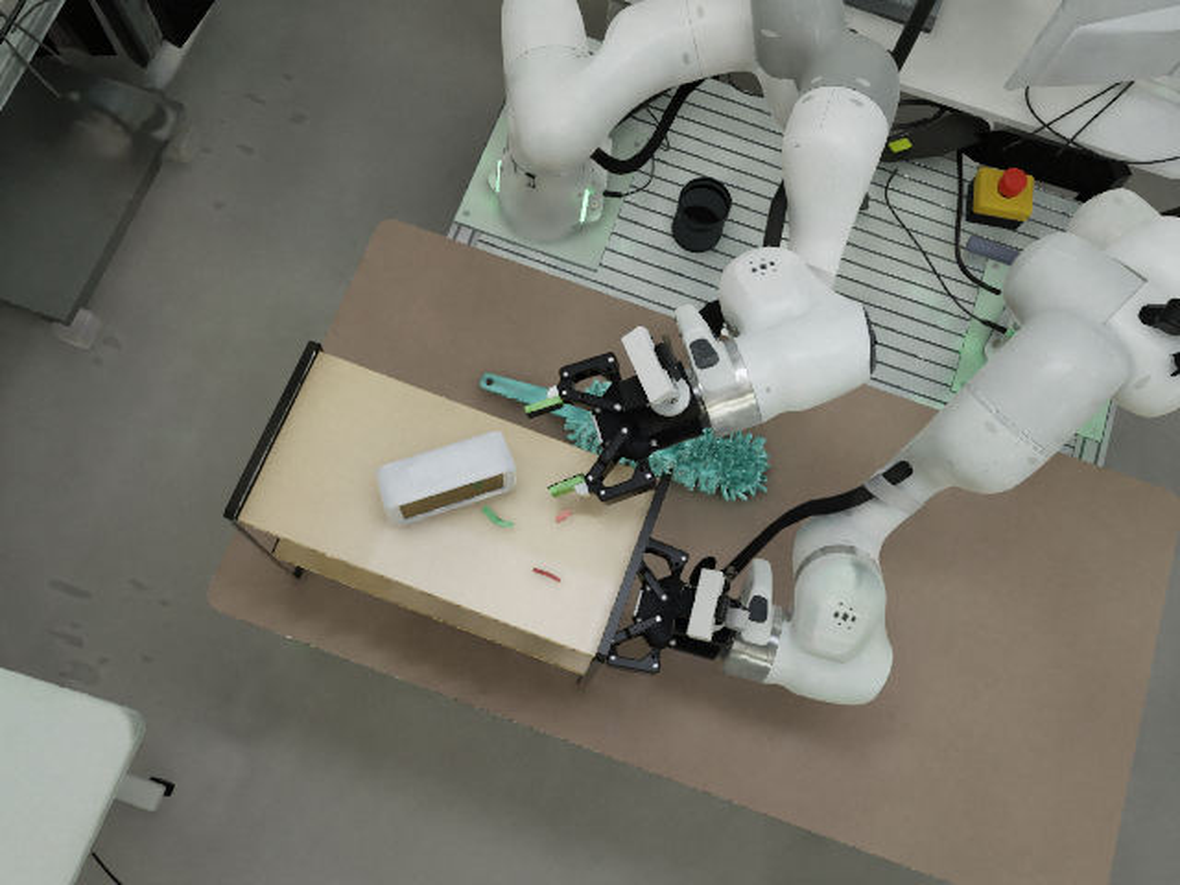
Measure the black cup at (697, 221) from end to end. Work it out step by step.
Physical size: about 11.9 cm
Endpoints: (688, 250), (712, 178)
Apparent size = sqrt((712 - 688)^2 + (250 - 178)^2) = 76 px
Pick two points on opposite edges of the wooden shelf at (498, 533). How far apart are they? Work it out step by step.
Physical size: about 41.2 cm
Endpoints: (258, 444), (632, 584)
Apparent size = sqrt((632 - 258)^2 + (584 - 444)^2) = 399 px
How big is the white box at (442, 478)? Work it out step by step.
Physical size: about 13.2 cm
Endpoints: (382, 498), (511, 457)
Apparent size = sqrt((511 - 382)^2 + (498 - 457)^2) = 135 px
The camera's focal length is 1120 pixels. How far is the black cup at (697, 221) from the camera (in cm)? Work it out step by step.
Depth = focal length * physical size / apparent size = 1120 * 11.9 / 76 = 175.4 cm
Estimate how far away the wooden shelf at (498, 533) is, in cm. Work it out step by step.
Depth = focal length * physical size / apparent size = 1120 * 41.2 / 399 = 115.6 cm
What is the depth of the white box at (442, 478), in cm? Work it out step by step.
Depth = focal length * physical size / apparent size = 1120 * 13.2 / 135 = 109.5 cm
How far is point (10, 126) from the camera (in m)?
2.451
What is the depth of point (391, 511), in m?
1.090
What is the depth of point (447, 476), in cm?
108.8
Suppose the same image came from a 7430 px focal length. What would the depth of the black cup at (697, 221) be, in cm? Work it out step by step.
Depth = focal length * physical size / apparent size = 7430 * 11.9 / 76 = 1163.4 cm
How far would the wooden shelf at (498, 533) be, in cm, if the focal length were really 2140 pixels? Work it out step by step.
Depth = focal length * physical size / apparent size = 2140 * 41.2 / 399 = 221.0 cm
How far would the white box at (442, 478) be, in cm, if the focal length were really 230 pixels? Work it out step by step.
Depth = focal length * physical size / apparent size = 230 * 13.2 / 135 = 22.5 cm
